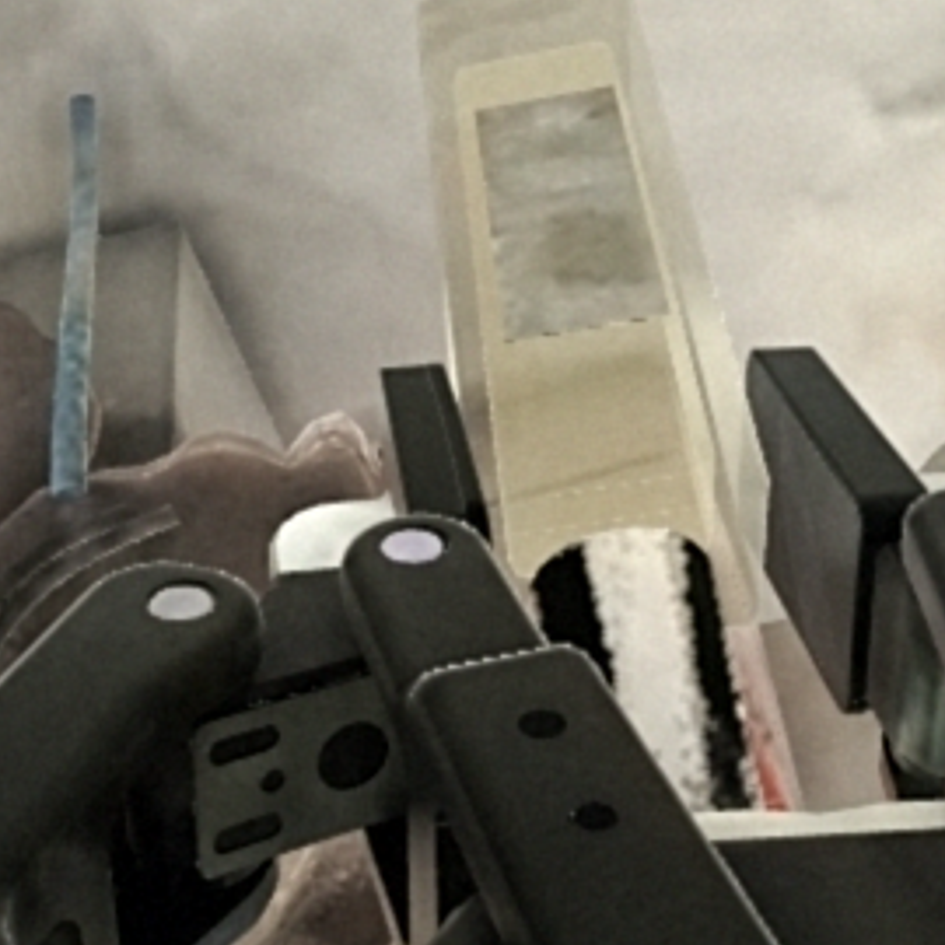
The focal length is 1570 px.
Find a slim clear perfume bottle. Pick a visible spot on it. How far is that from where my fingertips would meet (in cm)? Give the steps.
Where the fingertips would meet: at (587, 437), depth ≈ 17.1 cm
Slim clear perfume bottle: at (621, 425), depth ≈ 15.0 cm
Ahead = object depth - fingertip depth = 15.0 - 17.1 = -2.1 cm
Right of the fingertips ≈ 0.0 cm
Down from the fingertips ≈ -0.3 cm
Distance = √(ahead² + right² + down²) = √((-2.1)² + 0.0² + (-0.3)²) = 2.1 cm
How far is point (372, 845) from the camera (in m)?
0.124
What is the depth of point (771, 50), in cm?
26.2
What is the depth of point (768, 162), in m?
0.280
